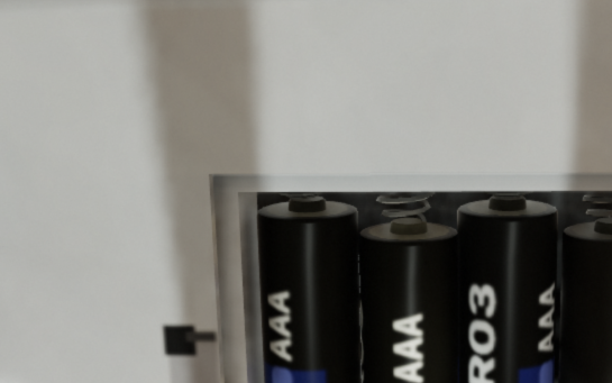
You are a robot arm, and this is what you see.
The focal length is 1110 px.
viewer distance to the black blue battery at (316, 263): 11.3 centimetres
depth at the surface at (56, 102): 11.0 centimetres
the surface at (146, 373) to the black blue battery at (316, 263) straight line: 2.1 centimetres
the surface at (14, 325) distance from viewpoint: 11.5 centimetres
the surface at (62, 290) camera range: 11.4 centimetres
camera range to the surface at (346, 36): 10.6 centimetres
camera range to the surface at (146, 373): 11.4 centimetres
